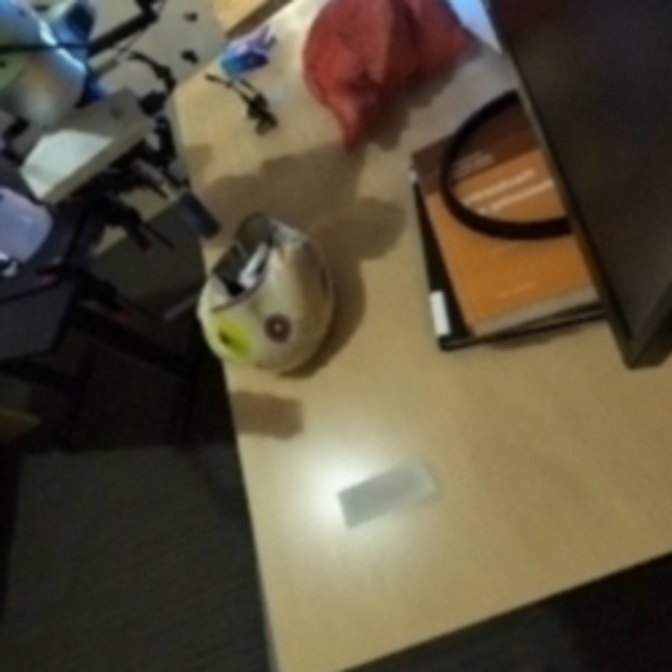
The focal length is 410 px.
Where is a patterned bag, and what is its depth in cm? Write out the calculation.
Pixel: (265, 338)
Endpoints: (237, 362), (302, 233)
Span in pixels = sqrt((302 - 237)^2 + (362 - 233)^2) = 144 px
Real span: about 17.1 cm
Depth = focal length * real span / span in pixels = 410 * 17.1 / 144 = 48.7 cm
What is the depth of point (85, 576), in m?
1.455
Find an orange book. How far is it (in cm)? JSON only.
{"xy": [495, 279], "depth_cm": 38.1}
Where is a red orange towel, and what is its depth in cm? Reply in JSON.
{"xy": [398, 25], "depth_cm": 55.1}
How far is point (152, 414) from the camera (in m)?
1.654
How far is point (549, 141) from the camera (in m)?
0.292
